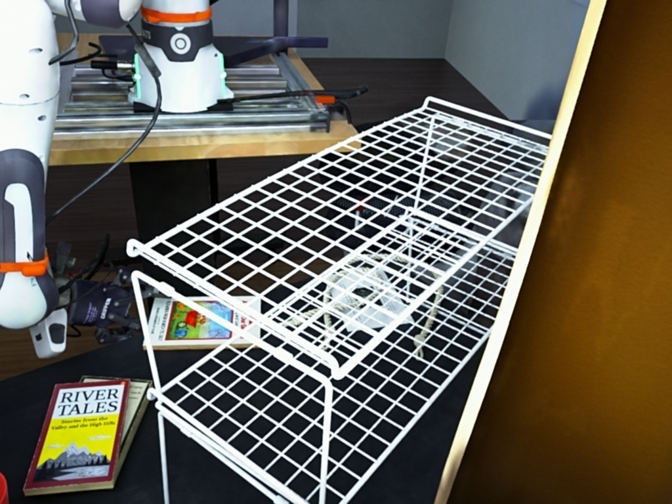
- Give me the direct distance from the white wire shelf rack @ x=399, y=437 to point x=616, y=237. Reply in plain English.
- Estimated: 15.2 in.
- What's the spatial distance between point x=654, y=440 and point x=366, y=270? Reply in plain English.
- Roughly 34.6 in in a straight line.
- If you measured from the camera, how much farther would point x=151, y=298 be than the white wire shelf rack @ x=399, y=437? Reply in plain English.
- I'd say 28.5 in.
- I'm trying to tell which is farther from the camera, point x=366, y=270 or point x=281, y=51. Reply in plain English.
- I think point x=281, y=51.
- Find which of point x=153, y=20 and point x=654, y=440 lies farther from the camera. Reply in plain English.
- I think point x=153, y=20.
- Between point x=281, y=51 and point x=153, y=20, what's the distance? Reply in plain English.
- That's roughly 21.8 in.
